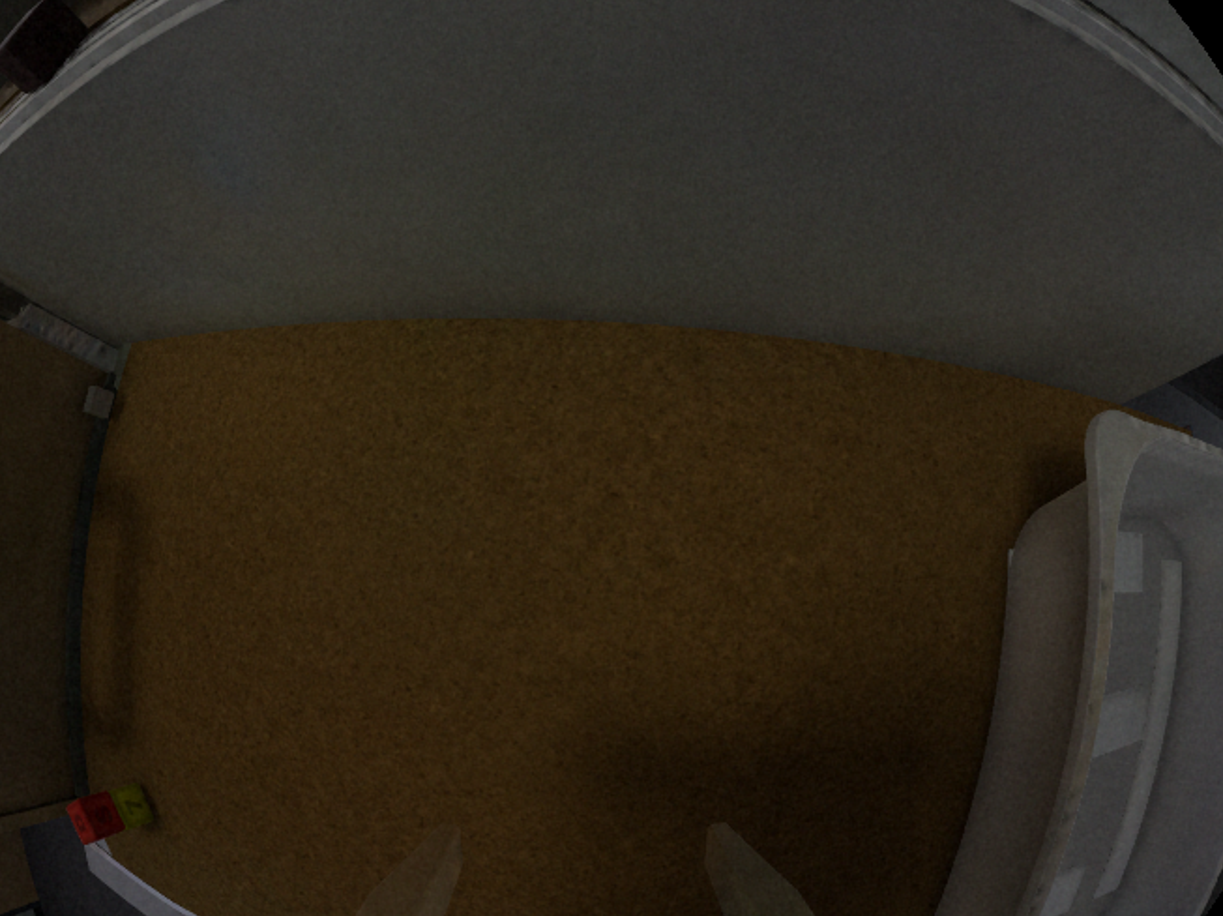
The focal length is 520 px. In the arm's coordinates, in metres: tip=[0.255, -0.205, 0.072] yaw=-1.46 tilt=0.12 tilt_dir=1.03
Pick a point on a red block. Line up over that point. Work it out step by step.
Red block: at (96, 817)
Where the gripper would land: (603, 747)
Error right in the picture ≈ -0.367 m
Error up in the picture ≈ -0.112 m
Picture right, in the arm's axes = (cos(yaw), sin(yaw)) = (cos(-1.46), sin(-1.46)) = (0.111, -0.994)
Picture up, in the arm's axes = (-sin(yaw), cos(yaw)) = (0.994, 0.111)
Move = error right × picture right + error up × picture up = -0.367 × (0.111, -0.994) + (-0.112) × (0.994, 0.111) = (-0.152, 0.352) m
Goal = tip + move = (0.255, -0.205) + (-0.152, 0.352) = (0.103, 0.147) m
Distance to move = √((-0.152)² + 0.352²) = 0.383 m
Lined up already (within 0.02 m)? 0.383 ≥ 0.02, so no
